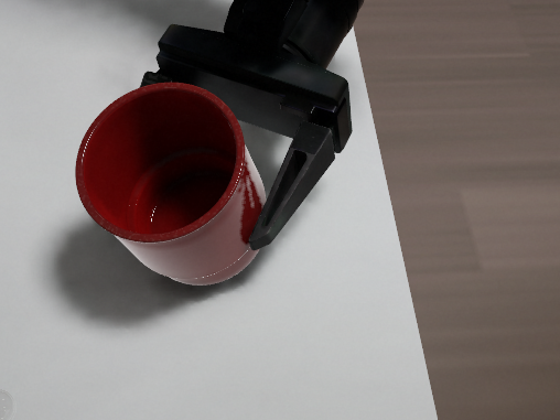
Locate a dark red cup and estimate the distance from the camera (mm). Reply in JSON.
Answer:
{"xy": [186, 212], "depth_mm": 525}

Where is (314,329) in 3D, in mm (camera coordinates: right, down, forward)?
(18, 62, 497)

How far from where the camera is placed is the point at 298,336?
0.493 metres

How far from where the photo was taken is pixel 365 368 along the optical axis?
48.1 centimetres

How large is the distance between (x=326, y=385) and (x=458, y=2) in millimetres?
1670

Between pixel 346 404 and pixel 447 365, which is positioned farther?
pixel 447 365

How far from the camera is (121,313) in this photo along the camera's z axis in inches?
19.71

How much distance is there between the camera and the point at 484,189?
1640 millimetres

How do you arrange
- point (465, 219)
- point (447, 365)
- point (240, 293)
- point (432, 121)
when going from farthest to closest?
point (432, 121)
point (465, 219)
point (447, 365)
point (240, 293)

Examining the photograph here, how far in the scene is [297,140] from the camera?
1.610ft

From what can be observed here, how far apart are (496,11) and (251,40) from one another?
5.267 feet

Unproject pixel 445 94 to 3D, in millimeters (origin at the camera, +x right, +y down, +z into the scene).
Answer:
(314, -219, 1812)

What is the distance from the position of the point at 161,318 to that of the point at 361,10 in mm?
1581

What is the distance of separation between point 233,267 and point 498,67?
1.478 metres

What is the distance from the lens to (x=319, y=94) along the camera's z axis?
0.487 meters

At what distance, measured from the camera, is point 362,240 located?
0.540m

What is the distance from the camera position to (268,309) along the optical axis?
505 mm

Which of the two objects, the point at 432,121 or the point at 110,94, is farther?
the point at 432,121
